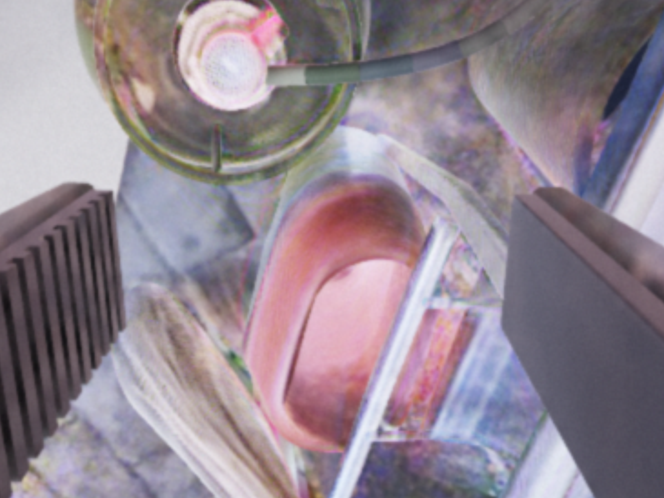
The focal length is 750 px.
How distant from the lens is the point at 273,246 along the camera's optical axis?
25.60 inches

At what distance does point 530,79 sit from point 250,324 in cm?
32.3

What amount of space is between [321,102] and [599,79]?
0.803 feet

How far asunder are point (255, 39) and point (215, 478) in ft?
1.355

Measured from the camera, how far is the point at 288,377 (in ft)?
1.978

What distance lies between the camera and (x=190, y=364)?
2.540ft

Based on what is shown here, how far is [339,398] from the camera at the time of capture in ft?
2.273

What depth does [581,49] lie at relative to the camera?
0.561 meters

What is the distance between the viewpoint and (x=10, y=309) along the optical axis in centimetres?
7.0

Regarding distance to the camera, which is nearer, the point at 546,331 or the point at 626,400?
the point at 626,400

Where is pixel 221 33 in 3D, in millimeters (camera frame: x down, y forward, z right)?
(-145, 522, -75)

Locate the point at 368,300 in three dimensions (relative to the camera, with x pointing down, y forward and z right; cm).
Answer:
(5.8, 81.5, 4.0)

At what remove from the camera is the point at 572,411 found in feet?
0.249

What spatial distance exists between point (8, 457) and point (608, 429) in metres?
0.056

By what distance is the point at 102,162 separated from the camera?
0.836m

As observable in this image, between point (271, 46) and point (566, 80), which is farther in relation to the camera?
point (566, 80)
